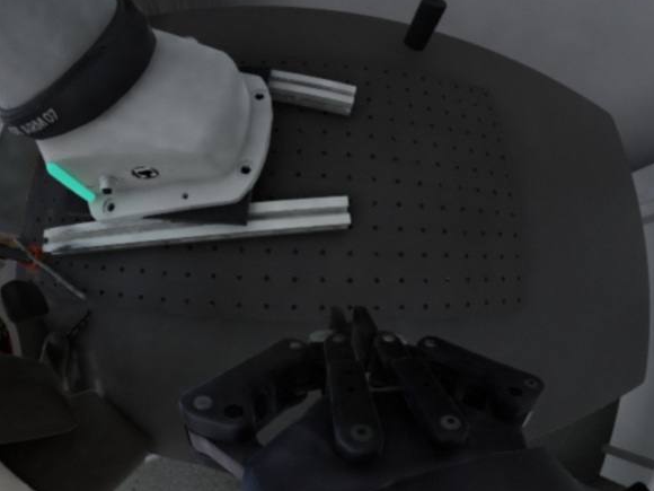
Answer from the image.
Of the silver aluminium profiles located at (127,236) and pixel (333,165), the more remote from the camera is pixel (333,165).
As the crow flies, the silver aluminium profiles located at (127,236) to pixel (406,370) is 25.5cm.
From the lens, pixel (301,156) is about 28.7cm away.
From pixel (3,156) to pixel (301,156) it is 53.7cm.
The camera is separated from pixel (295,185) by 28.1cm.
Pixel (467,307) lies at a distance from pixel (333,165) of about 20.1cm.
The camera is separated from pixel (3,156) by 27.0cm.
